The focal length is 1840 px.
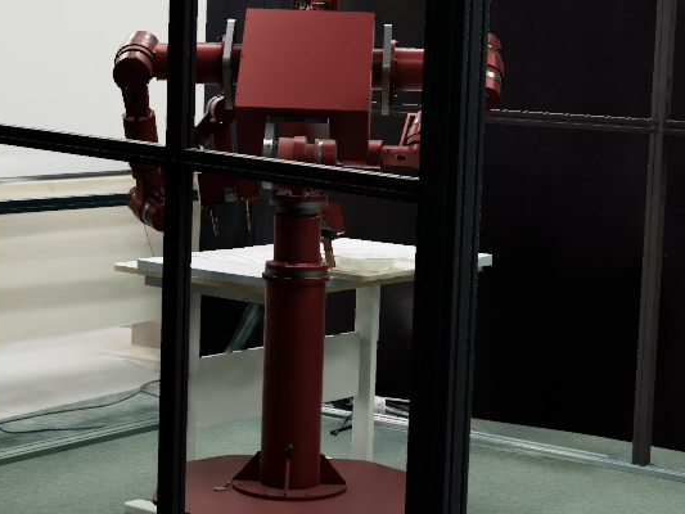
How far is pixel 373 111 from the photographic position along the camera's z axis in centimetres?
570.7

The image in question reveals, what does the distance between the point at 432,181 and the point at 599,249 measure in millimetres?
2597

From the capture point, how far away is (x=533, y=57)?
5.714m

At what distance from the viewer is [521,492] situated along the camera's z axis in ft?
16.348

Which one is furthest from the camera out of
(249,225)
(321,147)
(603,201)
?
(603,201)

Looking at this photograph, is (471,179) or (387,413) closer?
(471,179)

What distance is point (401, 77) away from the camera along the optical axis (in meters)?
4.044

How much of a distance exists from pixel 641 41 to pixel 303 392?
2.088m

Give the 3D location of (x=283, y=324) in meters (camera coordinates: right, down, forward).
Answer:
(-0.125, 0.143, 3.892)

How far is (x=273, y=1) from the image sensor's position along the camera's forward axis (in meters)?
5.876

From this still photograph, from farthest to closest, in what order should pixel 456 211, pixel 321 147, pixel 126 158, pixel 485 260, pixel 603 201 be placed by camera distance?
1. pixel 603 201
2. pixel 485 260
3. pixel 321 147
4. pixel 126 158
5. pixel 456 211

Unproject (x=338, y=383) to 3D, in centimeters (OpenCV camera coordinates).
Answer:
(-1.0, 34.3, 498.3)

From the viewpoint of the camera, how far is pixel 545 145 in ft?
18.783

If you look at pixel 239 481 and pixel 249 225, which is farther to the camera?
pixel 249 225

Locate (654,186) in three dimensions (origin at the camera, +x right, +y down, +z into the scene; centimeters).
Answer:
(87.8, -19.7, 517.4)

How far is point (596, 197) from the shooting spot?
565.3 centimetres

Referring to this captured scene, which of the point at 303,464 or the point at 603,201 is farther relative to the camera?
the point at 603,201

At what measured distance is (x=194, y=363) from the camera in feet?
14.644

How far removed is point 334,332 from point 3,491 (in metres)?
1.682

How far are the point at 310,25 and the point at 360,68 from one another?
0.571ft

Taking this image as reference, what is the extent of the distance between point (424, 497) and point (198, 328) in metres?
1.370

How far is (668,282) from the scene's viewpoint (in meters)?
5.531

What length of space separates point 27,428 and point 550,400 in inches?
63.97
